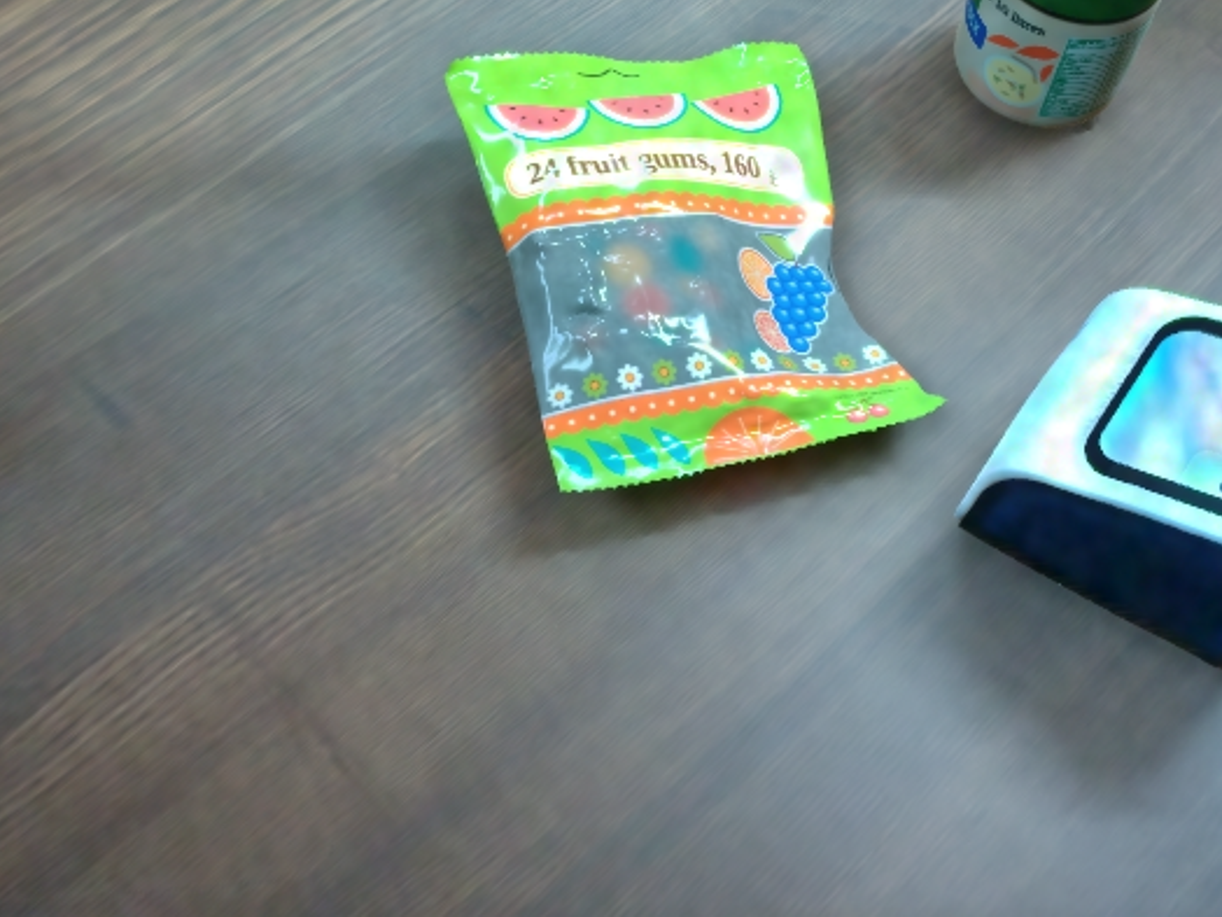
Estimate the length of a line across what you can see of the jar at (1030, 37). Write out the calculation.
Real size: about 6.4 cm
Edge pixels: (963, 15), (1128, 70)
Size in pixels = sqrt((1128 - 963)^2 + (70 - 15)^2) = 174 px
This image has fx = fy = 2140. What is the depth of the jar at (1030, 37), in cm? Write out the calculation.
Depth = focal length * real size / size in pixels = 2140 * 6.4 / 174 = 78.7 cm
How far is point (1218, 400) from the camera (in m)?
0.688
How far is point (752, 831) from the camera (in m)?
0.648
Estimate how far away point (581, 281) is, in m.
0.707
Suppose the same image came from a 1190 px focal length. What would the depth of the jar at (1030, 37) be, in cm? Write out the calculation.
Depth = focal length * real size / size in pixels = 1190 * 6.4 / 174 = 43.8 cm
